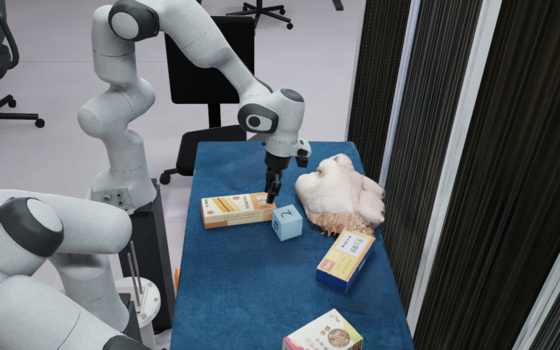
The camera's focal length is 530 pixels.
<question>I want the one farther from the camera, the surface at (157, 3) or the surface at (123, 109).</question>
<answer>the surface at (123, 109)</answer>
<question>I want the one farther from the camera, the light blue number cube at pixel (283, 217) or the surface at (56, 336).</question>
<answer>the light blue number cube at pixel (283, 217)</answer>
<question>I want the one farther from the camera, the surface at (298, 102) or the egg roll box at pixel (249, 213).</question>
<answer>the egg roll box at pixel (249, 213)</answer>
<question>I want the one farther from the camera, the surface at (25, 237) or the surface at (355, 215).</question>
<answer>the surface at (355, 215)</answer>
